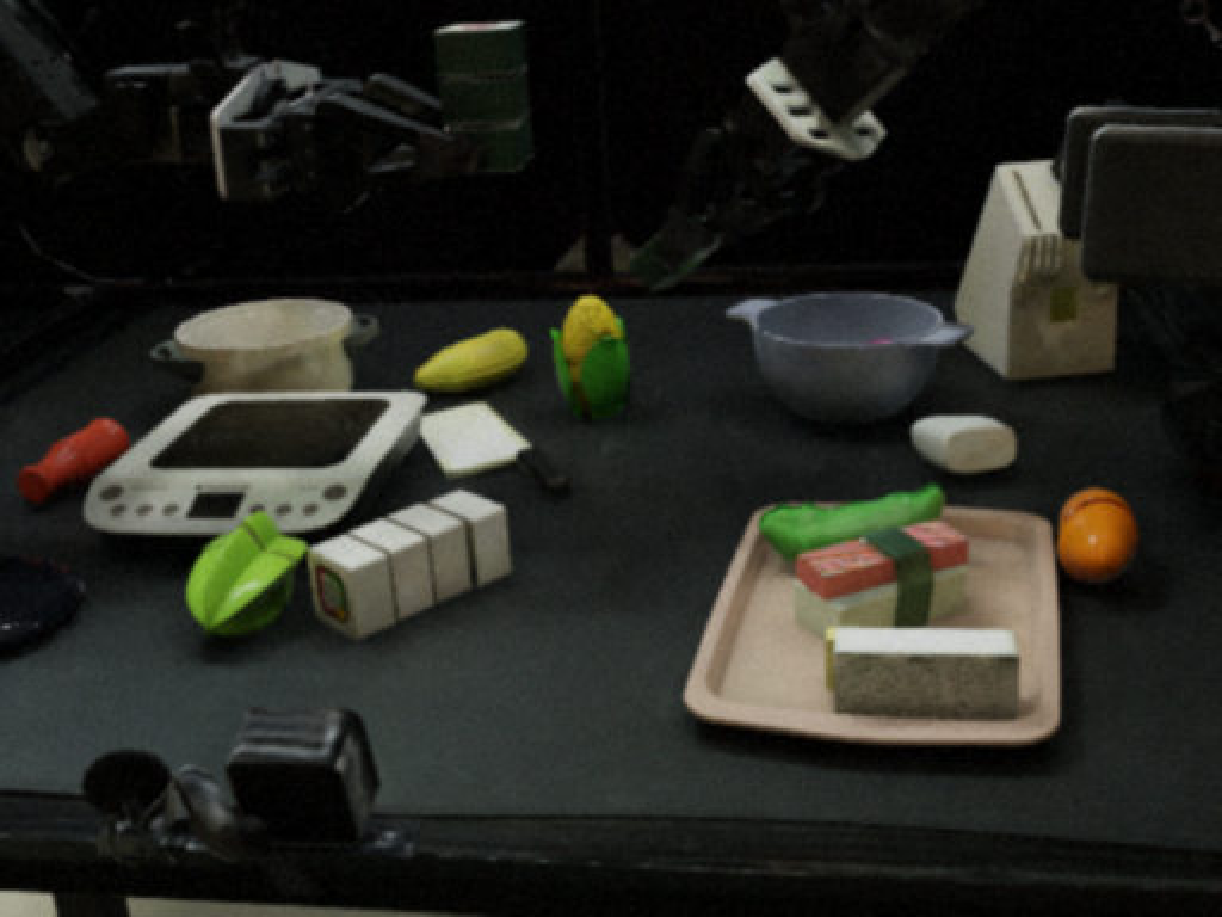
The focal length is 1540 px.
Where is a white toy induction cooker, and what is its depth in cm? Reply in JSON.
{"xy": [268, 452], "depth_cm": 86.4}
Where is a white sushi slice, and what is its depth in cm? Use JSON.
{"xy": [421, 517], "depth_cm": 75.5}
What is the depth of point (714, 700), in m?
0.62
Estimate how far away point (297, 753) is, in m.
0.54
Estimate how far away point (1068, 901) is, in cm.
52.5
